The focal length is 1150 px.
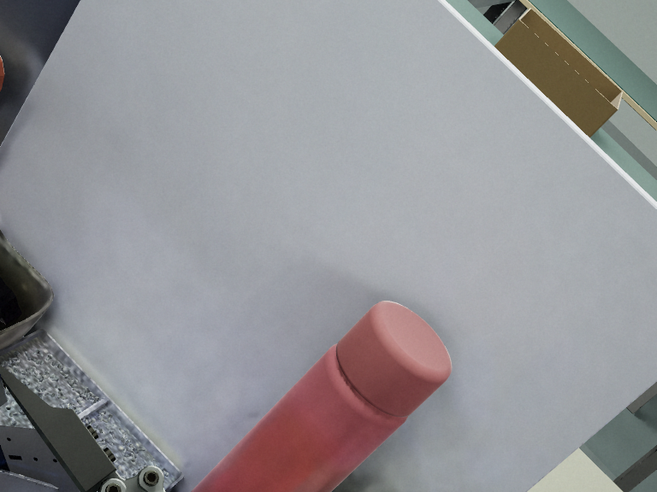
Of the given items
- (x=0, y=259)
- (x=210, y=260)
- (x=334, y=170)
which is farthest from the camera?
(x=0, y=259)

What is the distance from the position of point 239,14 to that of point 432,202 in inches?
7.09

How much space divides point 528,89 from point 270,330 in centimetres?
25.1

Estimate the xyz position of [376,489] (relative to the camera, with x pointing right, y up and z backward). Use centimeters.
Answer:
(3.4, -17.3, -82.0)

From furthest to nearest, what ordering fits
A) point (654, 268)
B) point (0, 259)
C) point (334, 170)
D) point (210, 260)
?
point (0, 259) → point (210, 260) → point (334, 170) → point (654, 268)

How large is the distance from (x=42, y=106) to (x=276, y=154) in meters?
0.188

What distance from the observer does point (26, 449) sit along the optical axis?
77.0 cm

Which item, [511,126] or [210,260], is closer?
[511,126]

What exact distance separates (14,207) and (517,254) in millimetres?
386

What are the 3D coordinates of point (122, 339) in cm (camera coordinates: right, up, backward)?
(-15.5, -7.0, -86.8)

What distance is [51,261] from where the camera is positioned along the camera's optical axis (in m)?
0.875

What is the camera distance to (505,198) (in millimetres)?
737

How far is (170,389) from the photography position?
0.863m

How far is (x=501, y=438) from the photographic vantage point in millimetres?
777

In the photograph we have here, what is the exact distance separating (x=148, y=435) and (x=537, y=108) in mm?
389

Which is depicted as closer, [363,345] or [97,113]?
[363,345]

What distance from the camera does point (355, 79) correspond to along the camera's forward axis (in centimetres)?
75.4

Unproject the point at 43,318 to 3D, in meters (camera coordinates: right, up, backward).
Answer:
(-0.220, -0.056, -0.890)

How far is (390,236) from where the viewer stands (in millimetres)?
771

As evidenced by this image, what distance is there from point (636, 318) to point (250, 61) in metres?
0.304

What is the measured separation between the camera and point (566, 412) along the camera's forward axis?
2.479 feet

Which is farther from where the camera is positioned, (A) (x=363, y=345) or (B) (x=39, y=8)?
(B) (x=39, y=8)

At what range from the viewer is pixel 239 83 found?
2.575 feet
